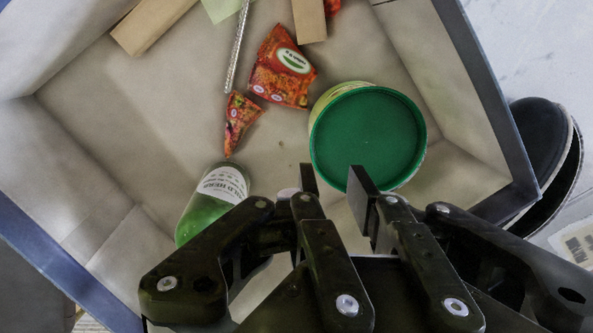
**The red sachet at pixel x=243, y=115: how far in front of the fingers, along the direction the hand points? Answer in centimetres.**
12.3 cm

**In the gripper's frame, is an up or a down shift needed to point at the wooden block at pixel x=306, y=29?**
up

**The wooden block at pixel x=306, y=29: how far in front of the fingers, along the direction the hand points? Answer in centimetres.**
11.5 cm

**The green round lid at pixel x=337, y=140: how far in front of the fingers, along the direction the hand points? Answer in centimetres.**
6.4 cm

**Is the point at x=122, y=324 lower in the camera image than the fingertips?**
yes

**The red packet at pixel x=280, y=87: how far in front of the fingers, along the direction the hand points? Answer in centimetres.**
12.2 cm

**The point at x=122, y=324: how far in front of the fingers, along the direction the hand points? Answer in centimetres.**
2.3 cm

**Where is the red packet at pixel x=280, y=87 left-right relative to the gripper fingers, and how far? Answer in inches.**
left: 1.0 in

